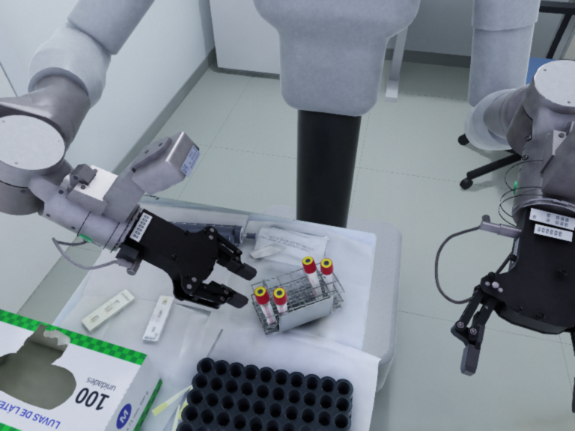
**Question:** From the camera, how far is the grey wire rack located at (320, 309)? (in meters) Digits only.
**Answer:** 0.555

**Question:** I wonder if the point at (434, 138) is further away from the camera than the white test cassette located at (107, 313).
**Answer:** yep

**Question:** how far away is the torn strip located at (266, 248) from the camera in this shot
(in meters) Digits only.
**Answer:** 0.649

